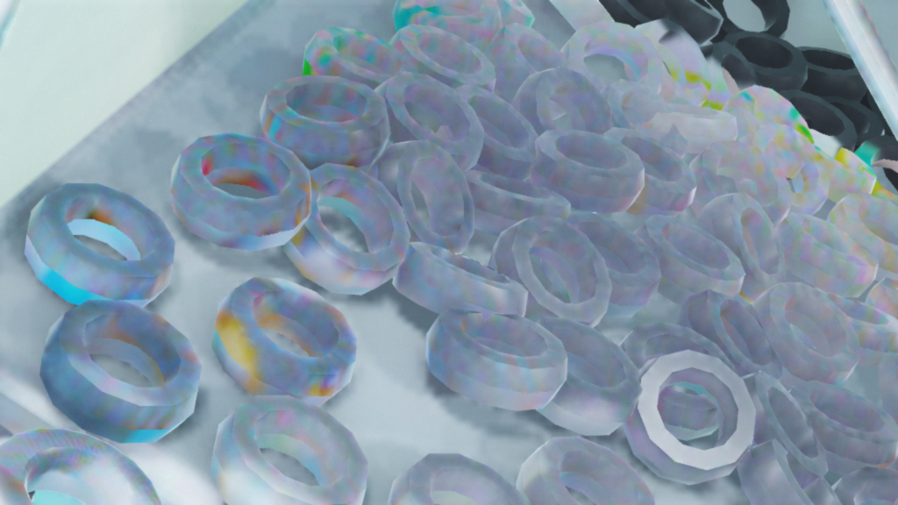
The true width of the ring located at 96,331 is three centimetres.
From the viewpoint of this photo, the ring located at 96,331 is forty centimetres away.
